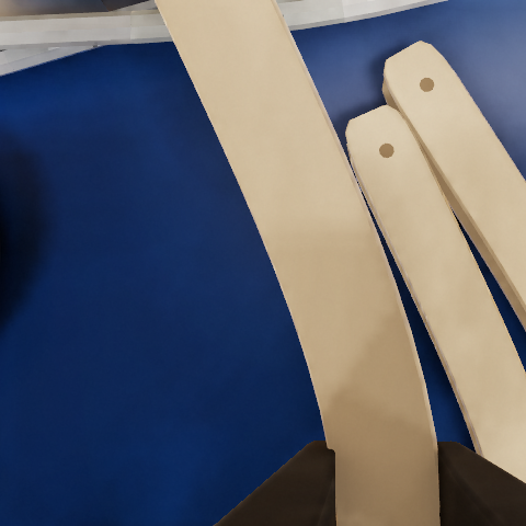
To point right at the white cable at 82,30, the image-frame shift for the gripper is up.
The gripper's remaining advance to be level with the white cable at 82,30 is 0.06 m.
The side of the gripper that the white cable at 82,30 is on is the left.
